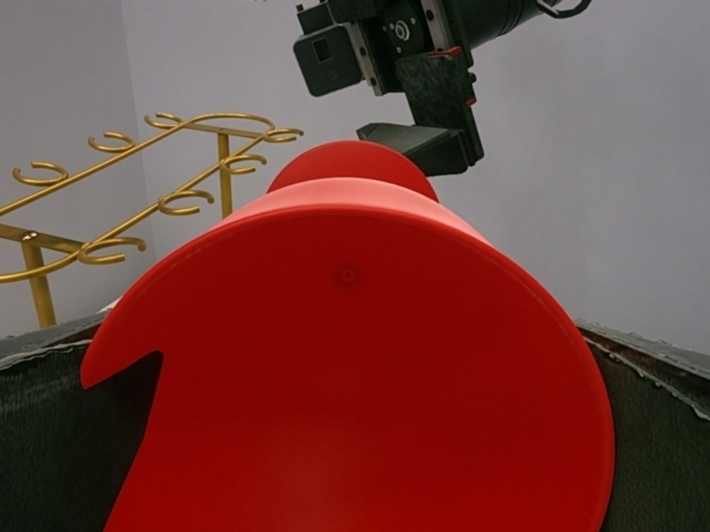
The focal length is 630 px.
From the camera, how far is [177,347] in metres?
0.139

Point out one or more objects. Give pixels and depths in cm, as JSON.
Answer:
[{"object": "gold wine glass rack", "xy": [46, 312], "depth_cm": 36.9}]

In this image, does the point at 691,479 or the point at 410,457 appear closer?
the point at 691,479

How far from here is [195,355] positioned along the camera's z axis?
0.488 feet

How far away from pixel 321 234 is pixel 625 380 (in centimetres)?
10.4

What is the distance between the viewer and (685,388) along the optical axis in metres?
0.077

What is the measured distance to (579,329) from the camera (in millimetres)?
107

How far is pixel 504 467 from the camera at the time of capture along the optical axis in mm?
129

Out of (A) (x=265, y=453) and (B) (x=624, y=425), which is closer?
(B) (x=624, y=425)

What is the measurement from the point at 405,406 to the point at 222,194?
0.431 m

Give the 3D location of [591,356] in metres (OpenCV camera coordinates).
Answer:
(0.033, 0.013, 0.089)

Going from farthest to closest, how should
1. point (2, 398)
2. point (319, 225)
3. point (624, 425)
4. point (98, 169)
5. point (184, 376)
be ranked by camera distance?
point (98, 169) → point (319, 225) → point (184, 376) → point (624, 425) → point (2, 398)

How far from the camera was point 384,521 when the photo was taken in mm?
140

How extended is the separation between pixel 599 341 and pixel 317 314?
0.104m

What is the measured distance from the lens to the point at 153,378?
0.406 ft

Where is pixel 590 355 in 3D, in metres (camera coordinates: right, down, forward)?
(0.033, 0.013, 0.089)

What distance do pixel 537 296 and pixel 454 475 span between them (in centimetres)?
7.0

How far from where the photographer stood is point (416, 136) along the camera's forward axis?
339 mm
